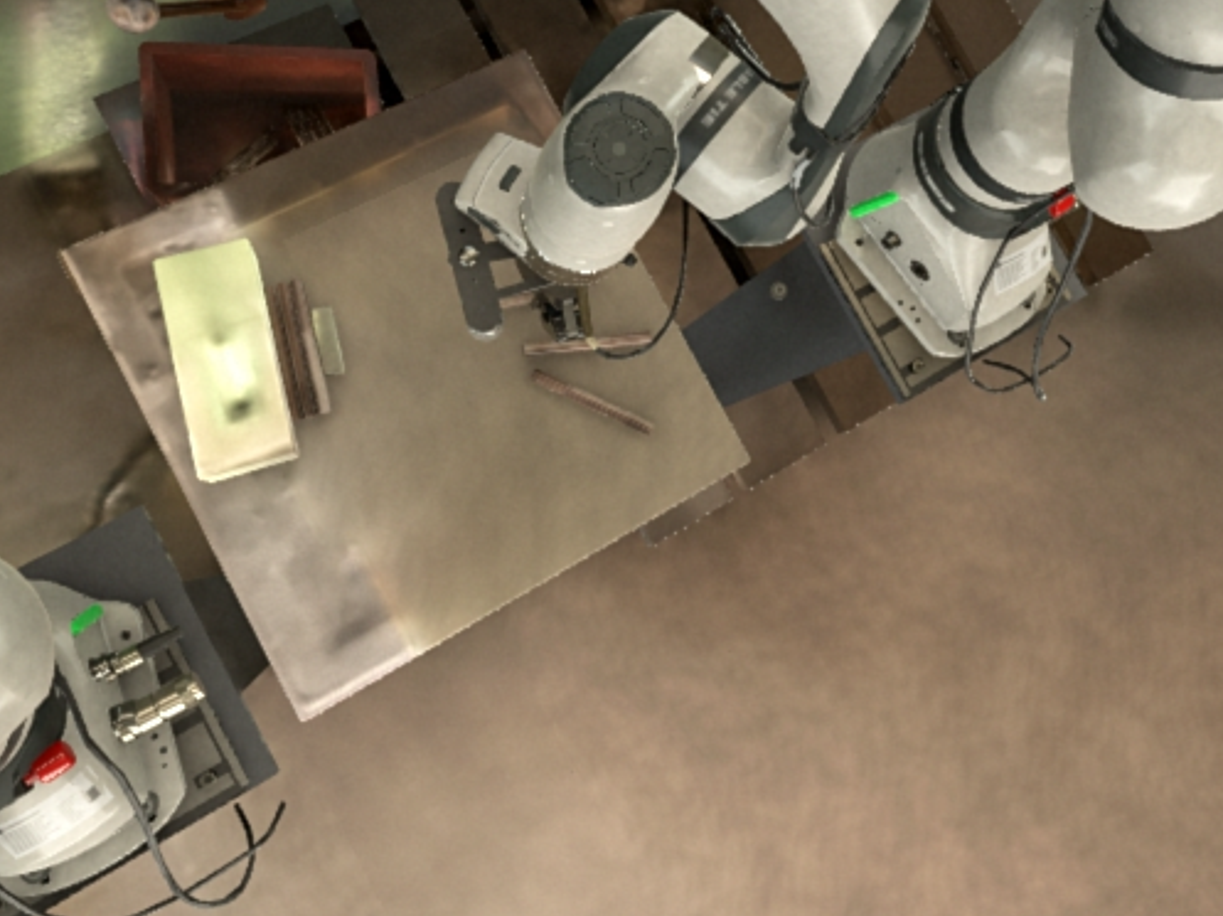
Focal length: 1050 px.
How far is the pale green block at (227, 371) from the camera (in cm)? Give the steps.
Real size: about 19.3 cm
Opposite edges: (201, 249), (249, 469)
Size in pixels = sqrt((249 - 201)^2 + (469 - 249)^2) = 225 px
Distance = focal length * real size / size in pixels = 1050 * 19.3 / 225 = 90.1 cm
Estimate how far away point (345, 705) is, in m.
1.581
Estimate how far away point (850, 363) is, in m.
1.686
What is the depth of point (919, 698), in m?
1.751
